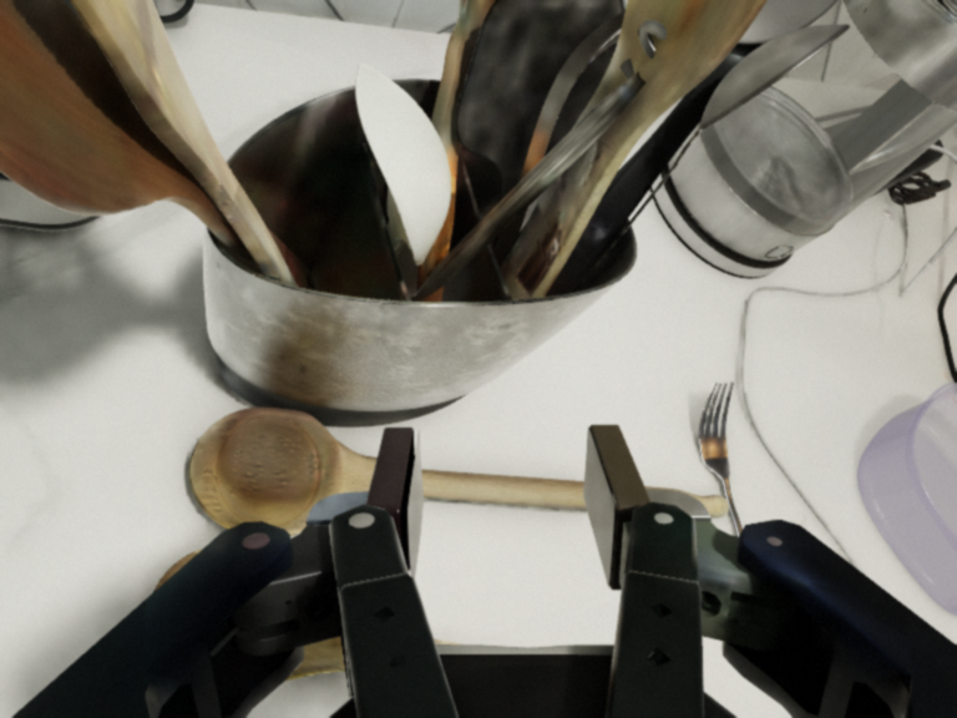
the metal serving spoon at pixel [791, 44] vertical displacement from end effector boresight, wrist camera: Up 10.4 cm
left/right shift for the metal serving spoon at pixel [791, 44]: Right 11.5 cm
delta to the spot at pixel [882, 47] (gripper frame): Right 24.8 cm, up 11.2 cm and forward 32.7 cm
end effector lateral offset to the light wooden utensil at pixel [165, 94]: Left 8.7 cm
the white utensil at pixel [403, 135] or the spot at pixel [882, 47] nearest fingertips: The white utensil at pixel [403, 135]
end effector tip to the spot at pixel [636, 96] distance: 14.8 cm
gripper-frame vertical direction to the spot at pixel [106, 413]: Down
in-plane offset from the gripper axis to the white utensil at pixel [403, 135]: Left 3.4 cm and up 7.2 cm
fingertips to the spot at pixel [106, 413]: 25.6 cm
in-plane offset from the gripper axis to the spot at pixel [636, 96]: Right 5.0 cm and up 8.5 cm
